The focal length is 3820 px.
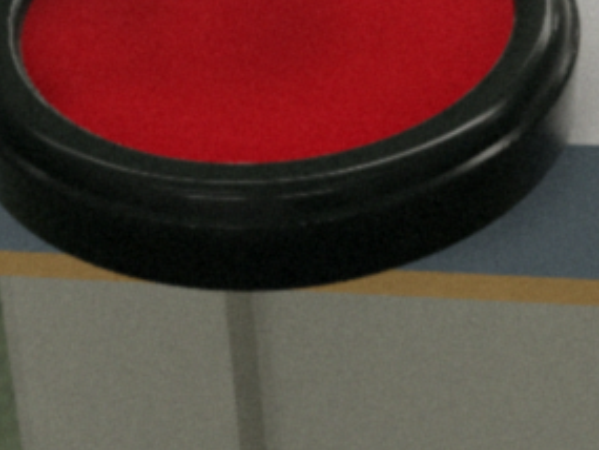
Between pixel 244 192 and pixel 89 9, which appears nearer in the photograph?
pixel 244 192

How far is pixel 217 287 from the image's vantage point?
15.89 inches

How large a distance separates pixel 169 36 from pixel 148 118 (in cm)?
1.5

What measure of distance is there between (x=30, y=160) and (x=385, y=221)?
3.9 centimetres

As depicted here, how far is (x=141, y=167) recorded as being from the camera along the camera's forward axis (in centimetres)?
40.1

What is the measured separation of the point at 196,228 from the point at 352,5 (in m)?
0.039

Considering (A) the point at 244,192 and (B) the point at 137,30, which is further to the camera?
(B) the point at 137,30

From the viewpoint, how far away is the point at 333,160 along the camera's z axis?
400 mm

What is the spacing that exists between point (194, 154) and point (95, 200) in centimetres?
1.2

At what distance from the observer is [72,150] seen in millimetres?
405

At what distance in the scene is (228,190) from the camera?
398 mm

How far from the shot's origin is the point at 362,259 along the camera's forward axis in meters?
0.402

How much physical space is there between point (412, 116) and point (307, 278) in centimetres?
2.1

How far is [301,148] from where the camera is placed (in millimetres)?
404

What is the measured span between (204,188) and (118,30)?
32 mm

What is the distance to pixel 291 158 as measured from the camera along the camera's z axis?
40.3cm

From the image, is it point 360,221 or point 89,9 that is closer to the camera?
point 360,221

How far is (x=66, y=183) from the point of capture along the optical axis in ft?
1.329

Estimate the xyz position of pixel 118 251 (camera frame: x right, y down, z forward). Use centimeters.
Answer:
(-1.9, 0.3, 40.5)

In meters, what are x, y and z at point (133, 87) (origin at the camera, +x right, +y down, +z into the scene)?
(-0.018, -0.015, 0.415)

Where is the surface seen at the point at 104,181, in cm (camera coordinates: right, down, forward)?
(-2.1, -0.5, 40.2)
